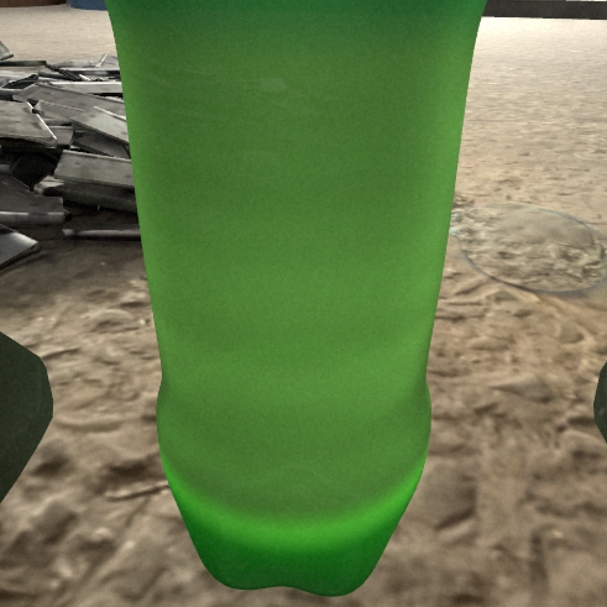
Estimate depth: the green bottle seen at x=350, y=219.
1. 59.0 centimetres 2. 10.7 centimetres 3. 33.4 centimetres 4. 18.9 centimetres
2
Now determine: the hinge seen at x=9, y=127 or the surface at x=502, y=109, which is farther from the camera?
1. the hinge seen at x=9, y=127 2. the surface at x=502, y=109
2
